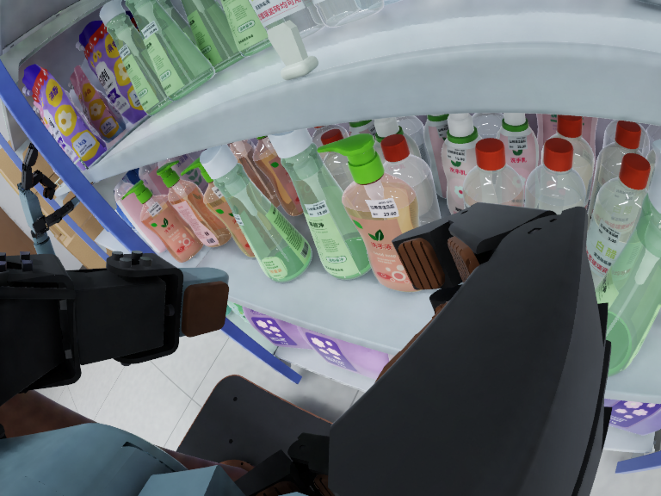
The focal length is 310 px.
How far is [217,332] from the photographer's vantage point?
4.047 feet

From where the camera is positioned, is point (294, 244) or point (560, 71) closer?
point (560, 71)

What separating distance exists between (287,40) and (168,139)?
14.4 centimetres

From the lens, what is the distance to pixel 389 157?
0.34 metres

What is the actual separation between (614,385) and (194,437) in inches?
32.85

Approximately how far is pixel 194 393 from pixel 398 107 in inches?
49.72

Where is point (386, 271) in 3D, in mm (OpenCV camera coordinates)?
(66, 28, 366)

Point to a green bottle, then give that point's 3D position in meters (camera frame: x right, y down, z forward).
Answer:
(272, 237), at (-0.082, -0.015, 0.437)

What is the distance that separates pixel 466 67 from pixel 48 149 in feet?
1.85

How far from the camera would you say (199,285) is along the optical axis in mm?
97

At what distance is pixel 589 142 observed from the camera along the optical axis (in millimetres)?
293

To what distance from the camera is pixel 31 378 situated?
0.05 metres

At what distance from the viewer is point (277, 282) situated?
49.9 centimetres

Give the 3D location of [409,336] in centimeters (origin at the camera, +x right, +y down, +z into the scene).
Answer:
(9.2, 10.3, 34.9)

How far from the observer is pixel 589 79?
6.7 centimetres

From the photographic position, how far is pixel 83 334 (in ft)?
0.21

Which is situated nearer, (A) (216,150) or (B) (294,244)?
(A) (216,150)

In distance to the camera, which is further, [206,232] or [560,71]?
[206,232]
